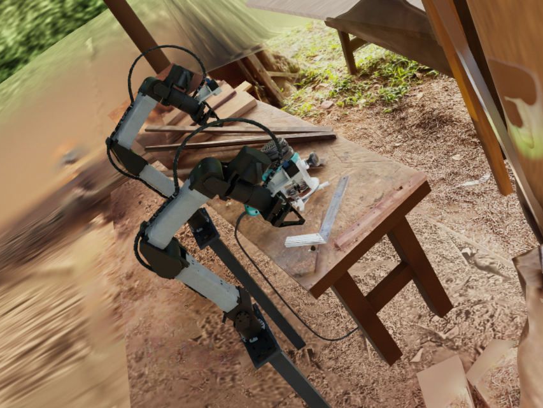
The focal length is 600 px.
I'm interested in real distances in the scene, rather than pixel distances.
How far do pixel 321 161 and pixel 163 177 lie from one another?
21.45 inches

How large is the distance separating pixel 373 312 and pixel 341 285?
215 millimetres

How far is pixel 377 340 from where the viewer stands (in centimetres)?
224.0

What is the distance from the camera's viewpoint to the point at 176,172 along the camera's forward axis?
135.6cm

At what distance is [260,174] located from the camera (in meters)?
1.352

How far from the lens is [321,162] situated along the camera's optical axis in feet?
6.890

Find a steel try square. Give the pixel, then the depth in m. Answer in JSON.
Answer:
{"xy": [312, 240], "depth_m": 1.837}

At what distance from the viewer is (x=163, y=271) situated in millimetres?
1452

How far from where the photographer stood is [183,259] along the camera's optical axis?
1.472m

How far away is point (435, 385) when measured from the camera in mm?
2122

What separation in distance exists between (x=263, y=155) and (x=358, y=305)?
3.086ft

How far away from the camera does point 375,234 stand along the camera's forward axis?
1777 mm

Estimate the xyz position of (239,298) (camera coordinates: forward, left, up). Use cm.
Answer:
(158.4, 8.3, -24.6)

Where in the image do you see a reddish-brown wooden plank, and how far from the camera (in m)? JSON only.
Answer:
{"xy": [363, 224], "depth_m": 1.772}

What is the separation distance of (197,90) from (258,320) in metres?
0.801

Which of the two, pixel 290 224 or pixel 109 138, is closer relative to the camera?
pixel 290 224

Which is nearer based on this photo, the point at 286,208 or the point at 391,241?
the point at 286,208

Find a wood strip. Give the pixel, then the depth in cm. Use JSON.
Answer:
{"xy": [195, 145], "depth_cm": 257.6}

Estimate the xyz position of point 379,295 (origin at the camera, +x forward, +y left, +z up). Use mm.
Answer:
(2183, -394, -333)

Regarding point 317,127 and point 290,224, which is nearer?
point 290,224
